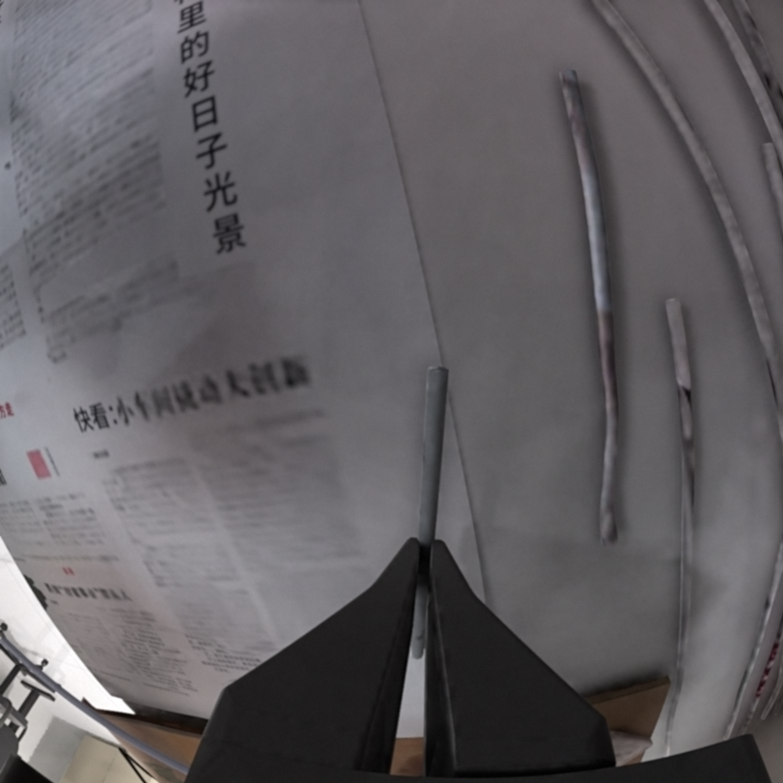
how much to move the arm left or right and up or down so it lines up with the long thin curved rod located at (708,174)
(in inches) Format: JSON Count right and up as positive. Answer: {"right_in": 3.1, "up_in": 4.3}
